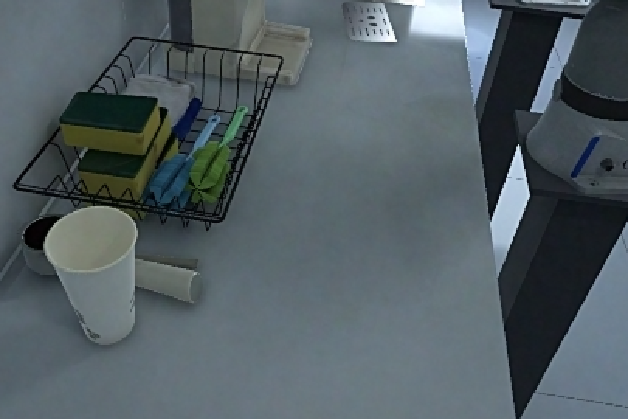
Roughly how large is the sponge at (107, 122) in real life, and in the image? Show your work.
True span ≈ 11.6 cm
Endpoints: (59, 119), (157, 126)
Apparent span = sqrt((157 - 59)^2 + (126 - 119)^2) = 98 px
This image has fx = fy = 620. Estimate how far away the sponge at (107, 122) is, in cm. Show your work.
Depth = focal length * true span / apparent span = 620 * 11.6 / 98 = 73.4 cm
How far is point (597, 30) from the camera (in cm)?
82.0
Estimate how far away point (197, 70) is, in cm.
107.4
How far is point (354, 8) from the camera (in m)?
1.317
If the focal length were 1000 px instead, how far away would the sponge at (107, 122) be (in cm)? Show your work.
Depth = focal length * true span / apparent span = 1000 * 11.6 / 98 = 118.4 cm
